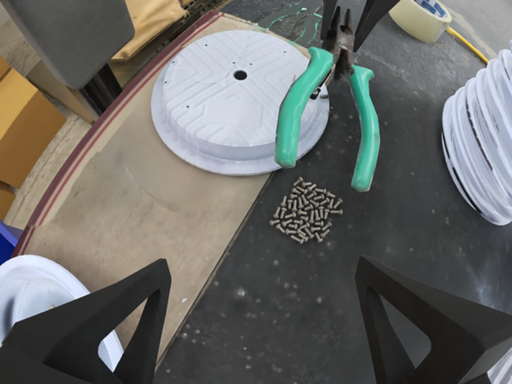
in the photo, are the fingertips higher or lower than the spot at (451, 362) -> Higher.
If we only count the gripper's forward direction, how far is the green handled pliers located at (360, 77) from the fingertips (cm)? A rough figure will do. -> 9cm.
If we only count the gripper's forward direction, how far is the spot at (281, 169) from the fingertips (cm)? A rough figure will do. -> 12cm.
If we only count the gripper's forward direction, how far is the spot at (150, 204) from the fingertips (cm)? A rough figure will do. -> 9cm.
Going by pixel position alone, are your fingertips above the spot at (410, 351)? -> Yes.
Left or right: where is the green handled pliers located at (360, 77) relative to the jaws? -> Right.
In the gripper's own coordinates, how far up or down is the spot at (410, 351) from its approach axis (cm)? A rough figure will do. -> Down: 14cm.
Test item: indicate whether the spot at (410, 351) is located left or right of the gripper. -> Right.
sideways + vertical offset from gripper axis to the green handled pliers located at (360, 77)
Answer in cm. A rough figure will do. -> Right: 7cm, then up: 9cm.
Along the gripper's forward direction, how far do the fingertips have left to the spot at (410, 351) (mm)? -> 16mm.
